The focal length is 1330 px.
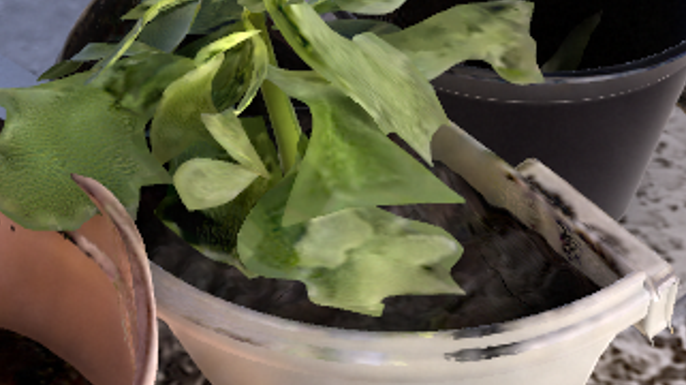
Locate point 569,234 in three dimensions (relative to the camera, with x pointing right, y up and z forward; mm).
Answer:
(62, -11, 361)

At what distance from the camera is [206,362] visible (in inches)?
15.90

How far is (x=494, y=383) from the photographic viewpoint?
0.361 meters

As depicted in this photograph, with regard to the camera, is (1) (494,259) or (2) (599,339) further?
(1) (494,259)

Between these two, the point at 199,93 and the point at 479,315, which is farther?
the point at 479,315

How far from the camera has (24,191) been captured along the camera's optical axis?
0.340 meters

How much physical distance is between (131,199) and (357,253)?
2.27 inches

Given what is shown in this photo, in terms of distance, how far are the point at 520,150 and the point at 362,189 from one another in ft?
0.426

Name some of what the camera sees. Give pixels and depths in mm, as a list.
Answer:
- green leafy plant [248, 210]: 338 mm

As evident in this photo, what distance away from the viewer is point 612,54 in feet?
1.709

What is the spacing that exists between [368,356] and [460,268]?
4.8 centimetres

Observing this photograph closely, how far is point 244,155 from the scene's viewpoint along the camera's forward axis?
0.302 meters

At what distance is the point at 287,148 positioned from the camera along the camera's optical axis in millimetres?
377

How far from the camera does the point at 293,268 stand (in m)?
0.320

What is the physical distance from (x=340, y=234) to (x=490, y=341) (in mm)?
47

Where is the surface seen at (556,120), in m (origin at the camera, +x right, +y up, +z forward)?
(0.067, 0.023, 0.416)

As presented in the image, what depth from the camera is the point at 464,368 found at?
337 mm
